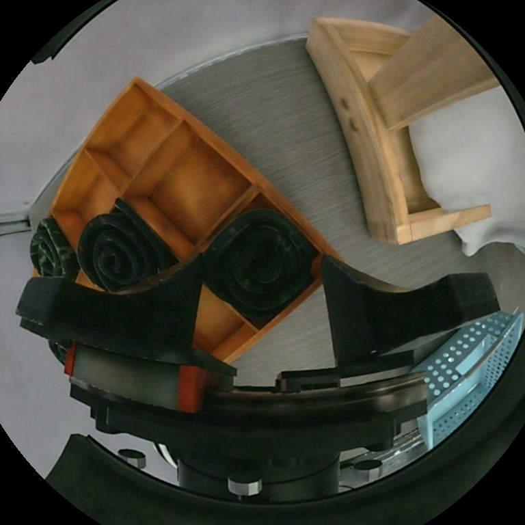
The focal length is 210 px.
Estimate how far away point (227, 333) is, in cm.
21.8
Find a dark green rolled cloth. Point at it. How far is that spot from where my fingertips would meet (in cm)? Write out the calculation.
Where the fingertips would meet: pixel (261, 251), depth ≈ 14.5 cm
Dark green rolled cloth: pixel (258, 302), depth ≈ 15.8 cm
Ahead = object depth - fingertip depth = 15.8 - 14.5 = 1.3 cm
Right of the fingertips ≈ -0.3 cm
Down from the fingertips ≈ 3.7 cm
Distance = √(ahead² + right² + down²) = √(1.3² + (-0.3)² + 3.7²) = 3.9 cm
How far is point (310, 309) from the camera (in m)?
0.22
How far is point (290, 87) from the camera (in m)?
0.17
